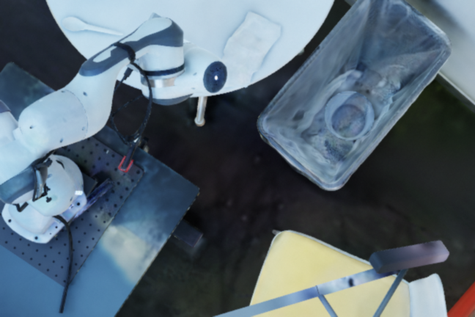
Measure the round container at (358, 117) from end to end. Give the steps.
Physical size ≈ 15.0 cm
Opposite edges: (331, 133), (366, 98)
Apparent size = sqrt((366 - 331)^2 + (133 - 98)^2) = 49 px
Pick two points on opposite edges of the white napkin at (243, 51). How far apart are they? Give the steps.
Physical size ≈ 9.9 cm
Opposite edges: (227, 41), (261, 62)
Apparent size = sqrt((261 - 227)^2 + (62 - 41)^2) = 40 px
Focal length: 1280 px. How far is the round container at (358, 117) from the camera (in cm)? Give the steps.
Depth = focal length * physical size / apparent size = 1280 * 15.0 / 49 = 391.8 cm
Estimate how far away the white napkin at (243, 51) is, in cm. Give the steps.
Depth = focal length * physical size / apparent size = 1280 * 9.9 / 40 = 316.8 cm
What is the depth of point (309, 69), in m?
3.466
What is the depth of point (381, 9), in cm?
354.0
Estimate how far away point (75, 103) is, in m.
2.523
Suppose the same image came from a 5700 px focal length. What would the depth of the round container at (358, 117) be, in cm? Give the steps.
Depth = focal length * physical size / apparent size = 5700 * 15.0 / 49 = 1744.9 cm
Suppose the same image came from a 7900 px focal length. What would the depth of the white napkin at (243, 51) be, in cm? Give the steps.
Depth = focal length * physical size / apparent size = 7900 * 9.9 / 40 = 1955.2 cm
